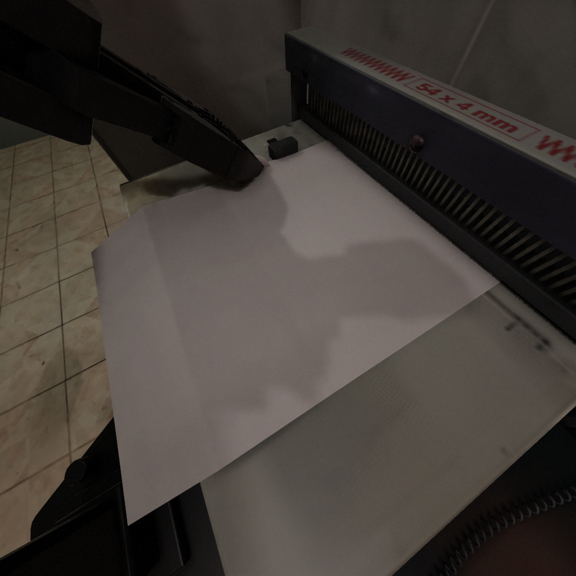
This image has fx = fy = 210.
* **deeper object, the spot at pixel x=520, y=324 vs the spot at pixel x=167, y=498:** The spot at pixel x=520, y=324.
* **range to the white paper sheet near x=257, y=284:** 6 inches.
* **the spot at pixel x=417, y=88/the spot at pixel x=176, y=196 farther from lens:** The spot at pixel x=176, y=196.
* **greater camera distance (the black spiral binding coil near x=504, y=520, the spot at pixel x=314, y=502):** The black spiral binding coil near x=504, y=520.
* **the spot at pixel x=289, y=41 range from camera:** 8 inches.
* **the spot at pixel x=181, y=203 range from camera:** 8 inches.
